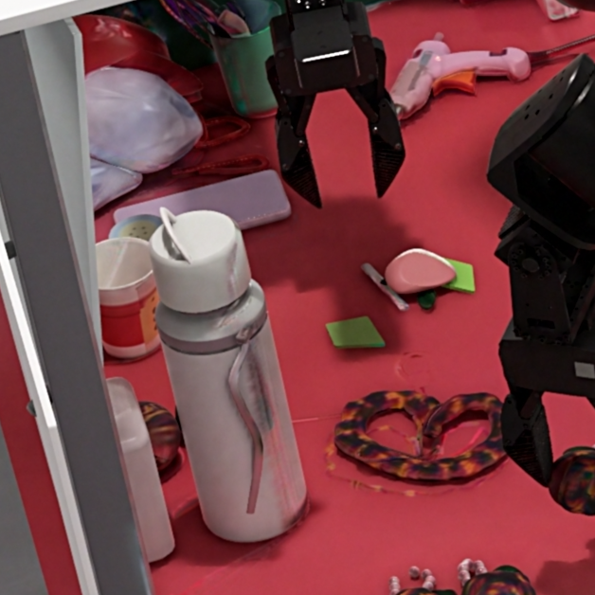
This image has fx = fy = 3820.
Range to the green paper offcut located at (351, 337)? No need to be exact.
3.1 metres.

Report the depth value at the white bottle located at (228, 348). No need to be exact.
Around 2.8 metres.

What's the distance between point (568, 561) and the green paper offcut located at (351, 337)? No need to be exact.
approx 0.3 metres

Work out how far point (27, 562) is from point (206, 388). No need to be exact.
Looks like 1.3 metres.

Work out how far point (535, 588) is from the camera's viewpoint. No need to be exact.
It's roughly 2.8 metres from the lens.

